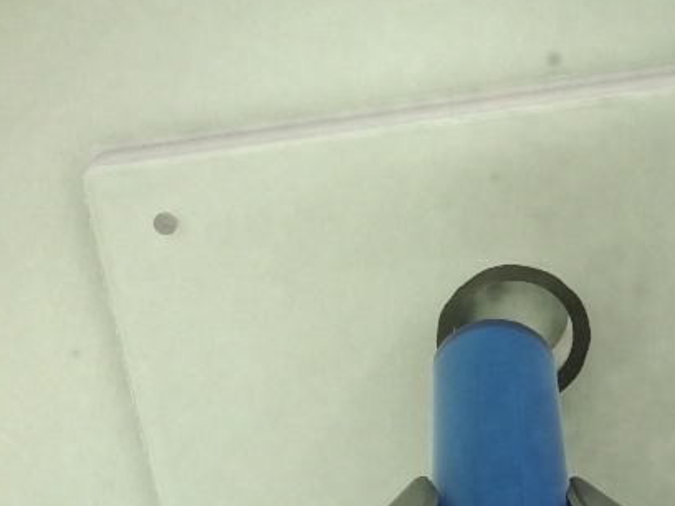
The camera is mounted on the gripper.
Estimate how far from the lens the point at (x=497, y=238) is. Round it.
Answer:
8 inches
Estimate how far from the lens the point at (x=45, y=171) is. Round it.
Answer:
8 inches
Estimate how far from the lens the blue peg near (x=503, y=379) is. Round it.
Answer:
7 inches
Estimate how far from the lens the point at (x=495, y=455) is. Round it.
Answer:
6 inches
Estimate how far from the lens the point at (x=548, y=159) is. Round it.
Answer:
8 inches
Estimate how far from the lens the point at (x=478, y=194) is. Round it.
Answer:
8 inches
